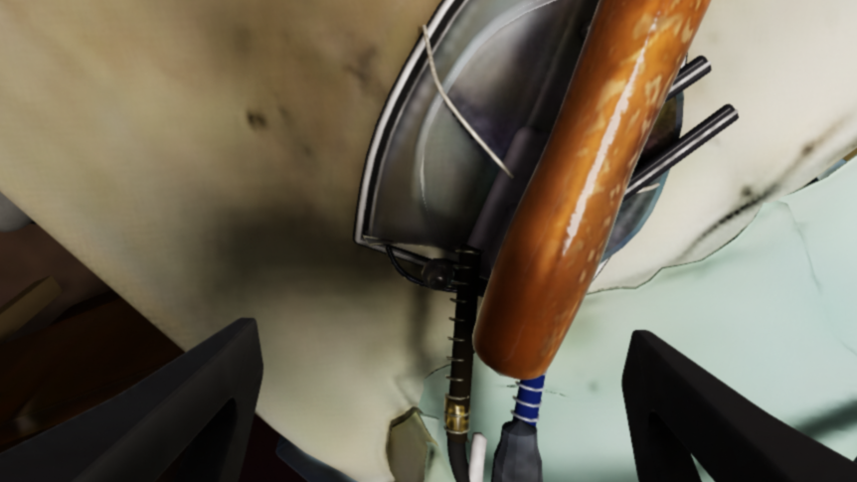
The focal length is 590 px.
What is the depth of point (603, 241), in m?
0.194
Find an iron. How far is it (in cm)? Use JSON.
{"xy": [491, 126], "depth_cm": 23.2}
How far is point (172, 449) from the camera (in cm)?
8.0
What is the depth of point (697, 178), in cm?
29.4
